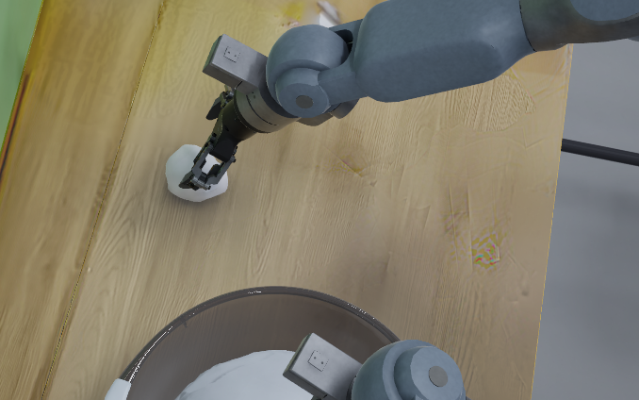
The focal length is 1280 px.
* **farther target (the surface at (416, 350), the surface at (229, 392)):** surface at (229, 392)
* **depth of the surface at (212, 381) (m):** 1.5
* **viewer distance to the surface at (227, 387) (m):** 1.5
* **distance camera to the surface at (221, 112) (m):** 1.6
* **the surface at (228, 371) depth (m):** 1.5
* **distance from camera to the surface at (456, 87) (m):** 1.3
